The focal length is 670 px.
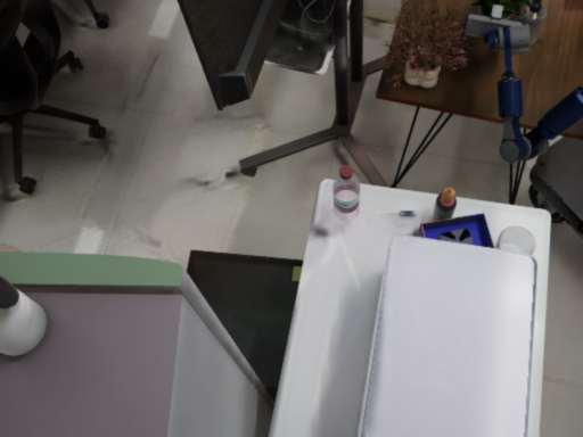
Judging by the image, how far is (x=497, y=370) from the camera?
4.481 ft

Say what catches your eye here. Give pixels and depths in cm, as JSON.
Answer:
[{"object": "green bottle", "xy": [443, 209], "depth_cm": 168.1}, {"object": "plastic bottle", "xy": [342, 192], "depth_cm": 164.6}]

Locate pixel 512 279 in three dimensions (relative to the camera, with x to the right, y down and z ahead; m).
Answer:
(0.473, 0.130, 1.438)

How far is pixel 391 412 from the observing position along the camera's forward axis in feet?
4.43

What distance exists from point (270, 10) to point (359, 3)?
71.6 centimetres

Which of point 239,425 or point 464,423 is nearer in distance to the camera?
point 464,423

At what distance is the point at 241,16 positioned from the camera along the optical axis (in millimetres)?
1553

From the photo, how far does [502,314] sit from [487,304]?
0.04 m

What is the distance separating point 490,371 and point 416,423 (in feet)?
0.61

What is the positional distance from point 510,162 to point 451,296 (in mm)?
481

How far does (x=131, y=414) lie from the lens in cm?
91.2

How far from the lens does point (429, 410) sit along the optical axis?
1.34 metres

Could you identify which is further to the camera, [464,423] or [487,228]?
[487,228]

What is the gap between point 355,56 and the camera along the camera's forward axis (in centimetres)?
256.5

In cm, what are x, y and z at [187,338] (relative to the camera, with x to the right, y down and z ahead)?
(-15.5, 17.9, 100.5)

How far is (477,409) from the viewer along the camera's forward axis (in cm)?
133.9

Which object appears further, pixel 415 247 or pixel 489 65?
pixel 489 65

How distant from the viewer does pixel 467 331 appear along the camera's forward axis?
1.40 meters
